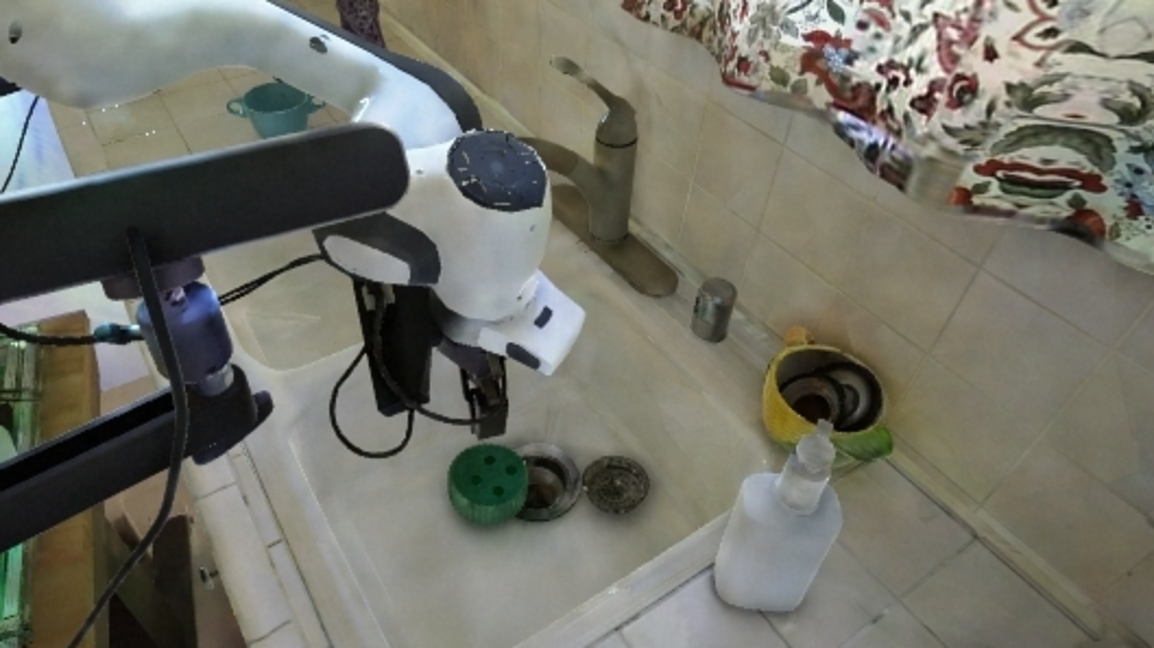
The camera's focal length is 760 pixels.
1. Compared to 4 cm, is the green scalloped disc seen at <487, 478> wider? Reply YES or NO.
YES
